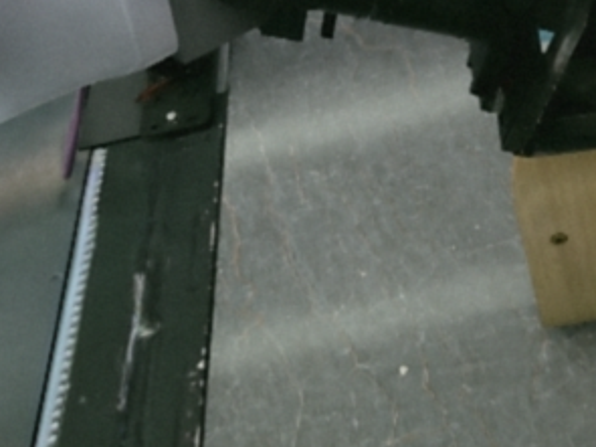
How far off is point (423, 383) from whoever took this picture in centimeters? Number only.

68.1

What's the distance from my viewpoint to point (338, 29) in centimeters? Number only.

97.3

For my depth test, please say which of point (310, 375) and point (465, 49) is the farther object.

point (465, 49)

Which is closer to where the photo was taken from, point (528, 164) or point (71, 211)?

point (528, 164)

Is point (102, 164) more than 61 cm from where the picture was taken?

Yes.

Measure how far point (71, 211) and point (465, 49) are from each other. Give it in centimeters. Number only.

39.1

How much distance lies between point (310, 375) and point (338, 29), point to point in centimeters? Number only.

40.0

